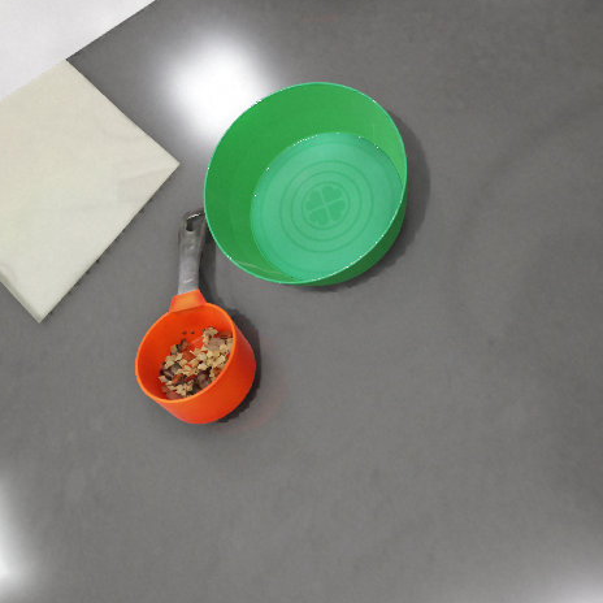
The true width of the green bowl at [334, 187] is 117 mm.
In terms of distance to the camera, between the paper at [27, 151] and the green bowl at [334, 187] the larger belongs to the paper.
